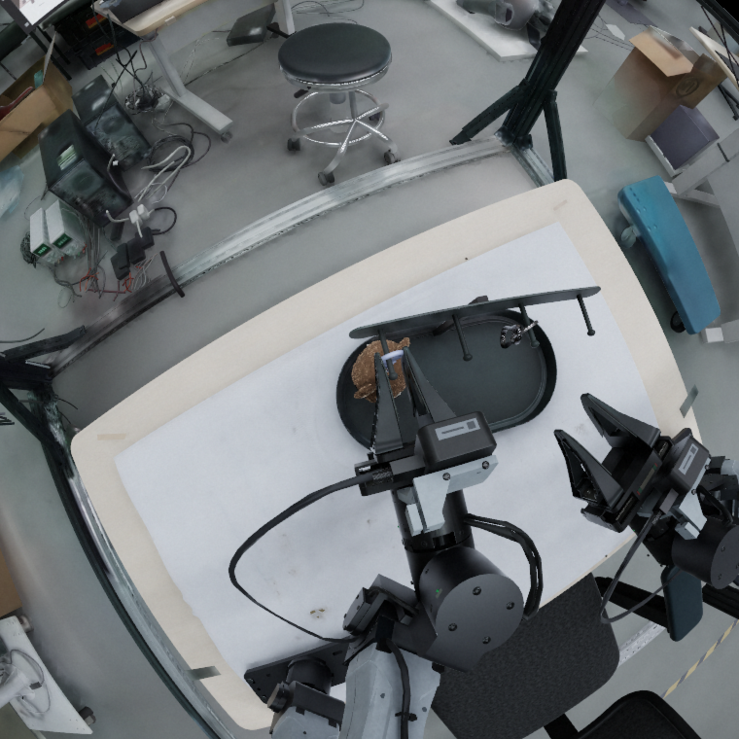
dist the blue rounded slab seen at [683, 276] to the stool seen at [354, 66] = 132.2cm.
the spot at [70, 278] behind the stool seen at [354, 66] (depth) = 35.8cm.
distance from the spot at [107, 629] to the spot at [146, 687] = 29.6cm.
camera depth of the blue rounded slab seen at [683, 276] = 107.7cm.
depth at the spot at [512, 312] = 47.9cm.
